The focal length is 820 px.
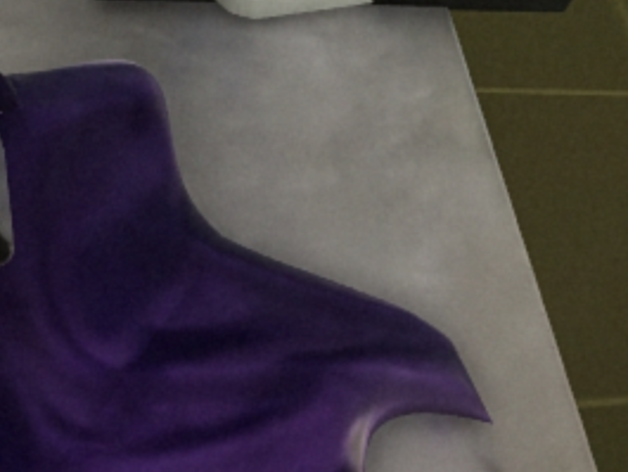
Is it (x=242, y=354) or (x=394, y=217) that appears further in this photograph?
(x=394, y=217)

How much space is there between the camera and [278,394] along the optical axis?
0.239m

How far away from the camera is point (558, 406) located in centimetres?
26.8

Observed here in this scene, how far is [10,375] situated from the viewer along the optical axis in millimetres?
210

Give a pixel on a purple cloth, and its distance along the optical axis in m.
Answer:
(228, 423), 0.232 m

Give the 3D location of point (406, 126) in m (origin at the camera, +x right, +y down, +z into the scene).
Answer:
(0.035, -0.041, 0.311)

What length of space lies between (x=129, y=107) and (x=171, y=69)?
8.2cm

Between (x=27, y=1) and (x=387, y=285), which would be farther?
(x=27, y=1)

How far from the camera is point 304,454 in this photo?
9.18 inches

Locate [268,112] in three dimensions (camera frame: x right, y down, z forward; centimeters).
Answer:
(-1.7, -4.5, 29.9)

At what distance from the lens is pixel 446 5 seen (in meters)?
0.348

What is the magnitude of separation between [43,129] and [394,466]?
0.456 ft

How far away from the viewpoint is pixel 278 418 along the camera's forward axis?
0.235 m

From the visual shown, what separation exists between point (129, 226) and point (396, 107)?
0.423 ft

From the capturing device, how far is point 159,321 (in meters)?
0.239

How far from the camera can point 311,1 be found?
0.322m

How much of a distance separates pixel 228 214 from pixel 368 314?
0.058m
